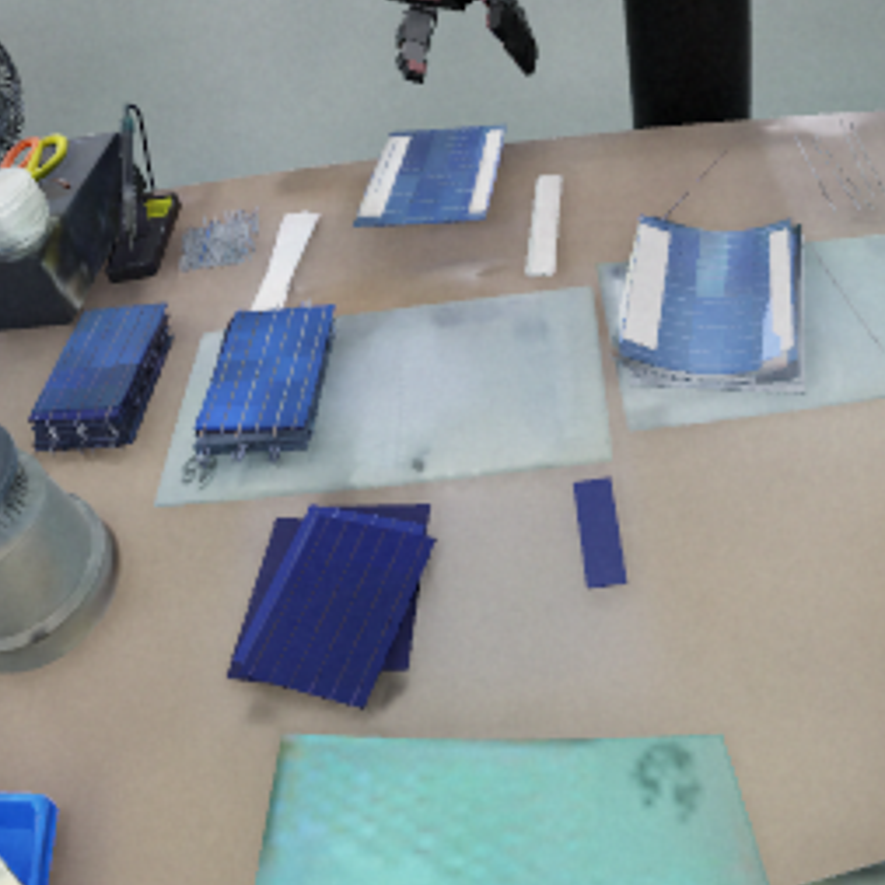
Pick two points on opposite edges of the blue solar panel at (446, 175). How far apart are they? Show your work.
Real size ~ 15.9 cm
Opposite edges: (367, 180), (496, 172)
Size in the image = sqrt((496 - 367)**2 + (180 - 172)**2) = 129 px
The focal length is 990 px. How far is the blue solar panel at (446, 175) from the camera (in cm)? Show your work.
Distance = focal length * real size / size in the image = 990 * 15.9 / 129 = 122.0 cm
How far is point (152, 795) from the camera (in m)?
0.621
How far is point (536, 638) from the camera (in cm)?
69.6
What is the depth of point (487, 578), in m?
0.740
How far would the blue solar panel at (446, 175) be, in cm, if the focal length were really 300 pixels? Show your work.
Distance = focal length * real size / size in the image = 300 * 15.9 / 129 = 37.0 cm
